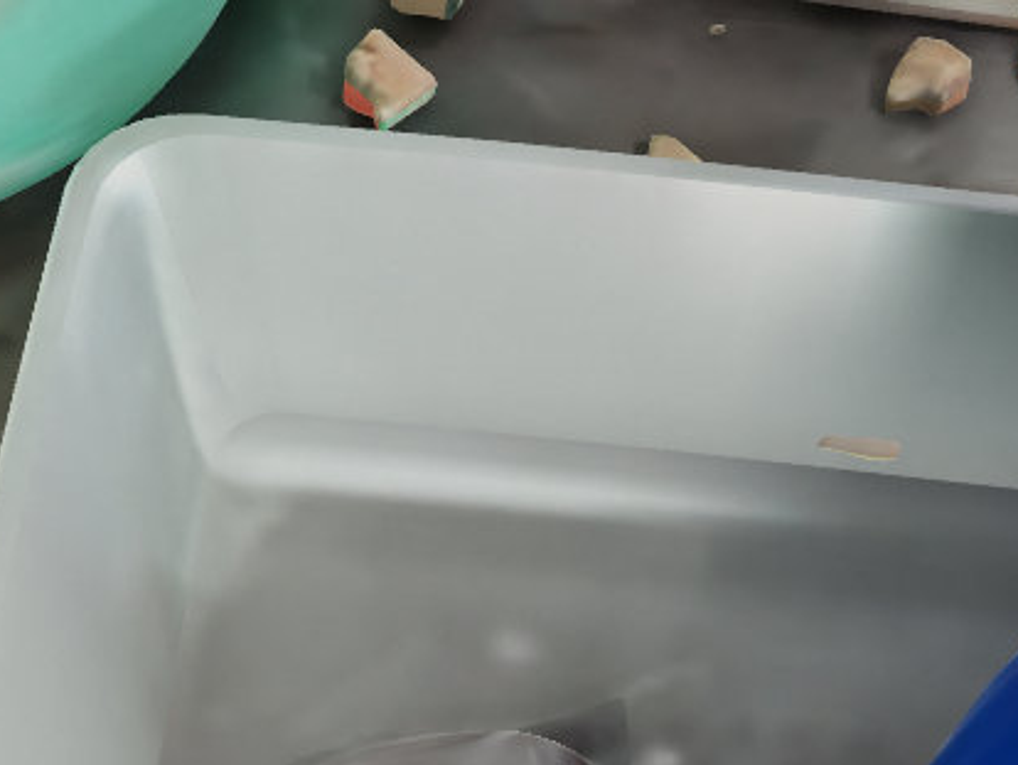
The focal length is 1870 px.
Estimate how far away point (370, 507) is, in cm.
45.4
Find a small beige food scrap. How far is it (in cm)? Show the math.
Location: (923, 70)
Edges: (892, 72), (971, 80)
Span in pixels = √((971 - 892)² + (80 - 72)²) = 79 px
Real span ≈ 2.1 cm
Depth = focal length × real span / span in pixels = 1870 × 2.1 / 79 = 49.7 cm
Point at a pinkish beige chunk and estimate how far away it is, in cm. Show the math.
Location: (372, 60)
Edges: (349, 54), (413, 110)
Span in pixels = √((413 - 349)² + (110 - 54)²) = 85 px
Real span ≈ 2.4 cm
Depth = focal length × real span / span in pixels = 1870 × 2.4 / 85 = 52.8 cm
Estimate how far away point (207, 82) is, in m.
0.53
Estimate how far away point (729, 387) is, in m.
0.44
